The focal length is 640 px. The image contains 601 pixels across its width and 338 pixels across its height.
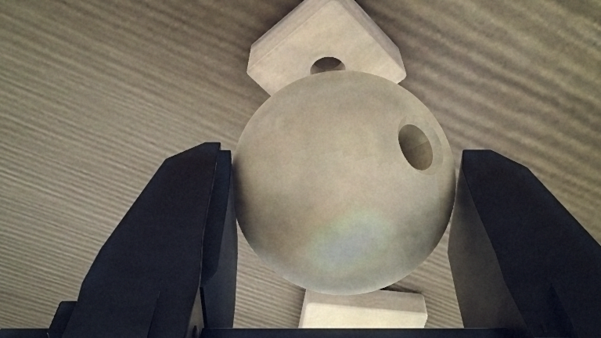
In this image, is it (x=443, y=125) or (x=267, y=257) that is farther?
(x=443, y=125)

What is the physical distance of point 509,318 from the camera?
0.089 meters

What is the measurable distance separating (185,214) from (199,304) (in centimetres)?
1.7

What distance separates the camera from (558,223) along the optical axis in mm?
100

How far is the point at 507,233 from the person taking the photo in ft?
0.322

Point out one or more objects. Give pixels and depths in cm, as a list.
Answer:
- wooden ball [370,213]: 10.3 cm

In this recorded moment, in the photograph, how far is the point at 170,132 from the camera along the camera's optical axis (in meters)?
0.196

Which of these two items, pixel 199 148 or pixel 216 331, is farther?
pixel 199 148

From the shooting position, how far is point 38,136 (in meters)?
0.197

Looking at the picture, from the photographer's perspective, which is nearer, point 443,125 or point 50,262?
point 443,125

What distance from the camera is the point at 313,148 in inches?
4.08

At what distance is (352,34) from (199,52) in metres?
0.047

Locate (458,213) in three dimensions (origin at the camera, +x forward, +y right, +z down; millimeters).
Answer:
(117, 29, 8)

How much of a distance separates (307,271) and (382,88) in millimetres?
34

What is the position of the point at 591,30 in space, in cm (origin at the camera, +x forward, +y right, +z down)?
(17.7, 8.1, -3.8)

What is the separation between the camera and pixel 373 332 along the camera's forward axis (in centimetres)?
8.9

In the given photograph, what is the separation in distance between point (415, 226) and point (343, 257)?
0.013 metres

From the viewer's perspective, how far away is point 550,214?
102mm
